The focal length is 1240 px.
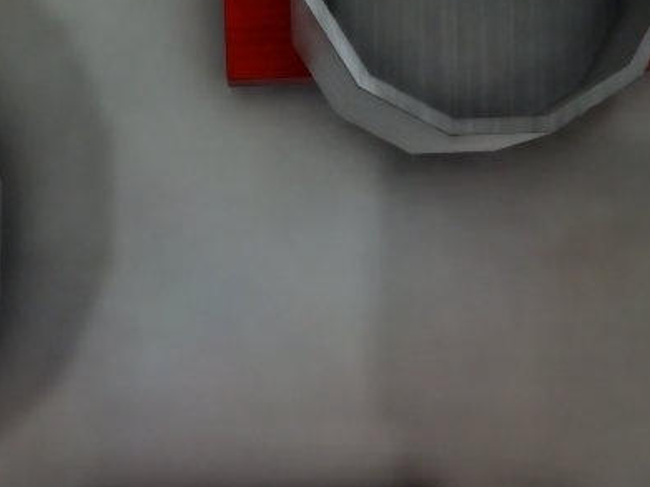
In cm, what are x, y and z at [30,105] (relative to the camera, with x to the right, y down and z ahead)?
(-4.6, -2.1, 19.1)

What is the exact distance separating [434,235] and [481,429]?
3.1cm

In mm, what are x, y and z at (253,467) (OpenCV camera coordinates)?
(-11, 34, 190)

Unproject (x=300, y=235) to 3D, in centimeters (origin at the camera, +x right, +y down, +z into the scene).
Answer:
(-0.4, -0.1, 19.2)

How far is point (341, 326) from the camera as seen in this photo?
0.19 meters

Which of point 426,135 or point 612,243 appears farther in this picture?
point 612,243

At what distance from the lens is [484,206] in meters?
0.19

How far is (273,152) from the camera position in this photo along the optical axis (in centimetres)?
19.3

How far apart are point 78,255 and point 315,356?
4.0 centimetres

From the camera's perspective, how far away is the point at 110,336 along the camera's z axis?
19.0 centimetres

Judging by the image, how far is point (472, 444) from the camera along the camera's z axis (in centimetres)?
19.2

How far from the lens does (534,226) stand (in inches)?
7.66

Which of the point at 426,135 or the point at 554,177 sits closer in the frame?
the point at 426,135

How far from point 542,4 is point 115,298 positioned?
0.252 ft

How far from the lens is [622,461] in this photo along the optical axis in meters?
0.19

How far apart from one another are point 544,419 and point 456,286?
2.4 cm

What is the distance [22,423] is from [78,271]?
25 millimetres

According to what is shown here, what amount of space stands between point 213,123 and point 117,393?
0.04 m

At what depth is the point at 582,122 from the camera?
0.20m

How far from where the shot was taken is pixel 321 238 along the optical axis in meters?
0.19

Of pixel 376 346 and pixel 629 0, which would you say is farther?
pixel 376 346
